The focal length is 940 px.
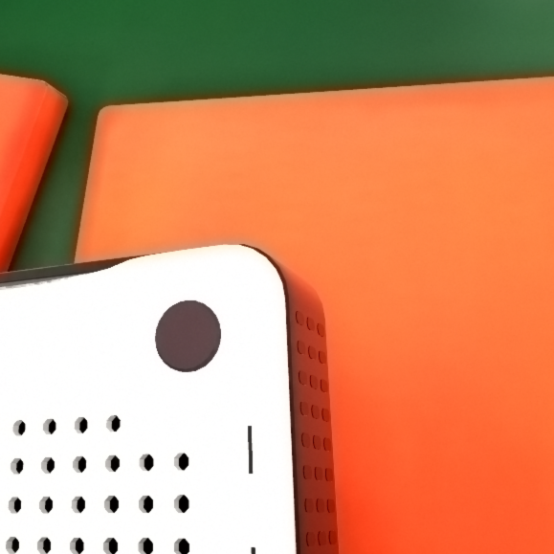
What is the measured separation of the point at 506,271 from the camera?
198 mm

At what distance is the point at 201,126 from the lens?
22.9 cm

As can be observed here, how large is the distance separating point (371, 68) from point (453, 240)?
5.4 centimetres

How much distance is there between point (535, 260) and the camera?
0.645 ft

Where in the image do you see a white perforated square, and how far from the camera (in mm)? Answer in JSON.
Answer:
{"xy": [24, 358], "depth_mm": 148}

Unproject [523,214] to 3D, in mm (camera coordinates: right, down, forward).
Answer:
(50, -13, 199)

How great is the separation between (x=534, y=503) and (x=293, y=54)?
0.392ft

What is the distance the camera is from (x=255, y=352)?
0.14 metres

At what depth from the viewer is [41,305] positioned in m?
0.15

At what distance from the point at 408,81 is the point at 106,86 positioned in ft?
0.28

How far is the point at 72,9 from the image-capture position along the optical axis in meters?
0.27

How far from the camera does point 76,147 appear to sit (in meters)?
0.26

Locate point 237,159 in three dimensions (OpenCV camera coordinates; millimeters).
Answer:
(-9, -28, 224)

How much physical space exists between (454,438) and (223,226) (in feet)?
0.23

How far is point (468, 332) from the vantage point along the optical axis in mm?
198
